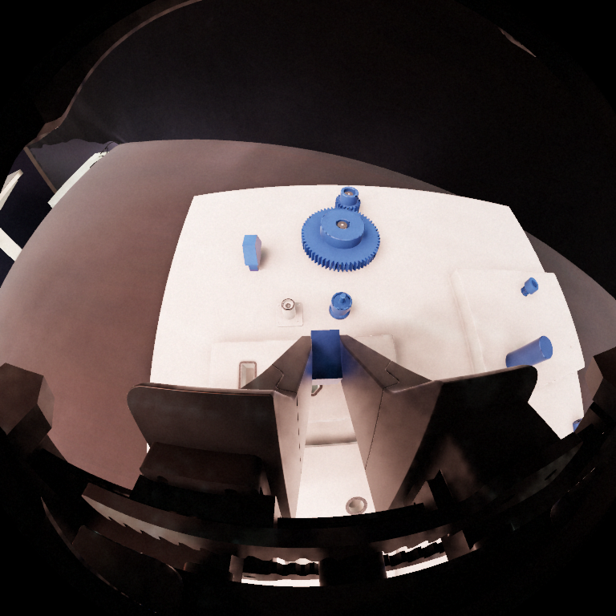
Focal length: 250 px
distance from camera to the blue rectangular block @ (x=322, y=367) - 0.098 m
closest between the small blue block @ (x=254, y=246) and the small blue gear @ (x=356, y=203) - The small blue block
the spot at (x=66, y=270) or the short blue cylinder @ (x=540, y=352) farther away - The spot at (x=66, y=270)
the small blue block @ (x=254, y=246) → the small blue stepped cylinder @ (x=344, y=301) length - 0.071 m
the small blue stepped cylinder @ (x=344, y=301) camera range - 0.159 m
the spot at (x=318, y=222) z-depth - 0.194 m
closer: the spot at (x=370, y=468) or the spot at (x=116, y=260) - The spot at (x=370, y=468)
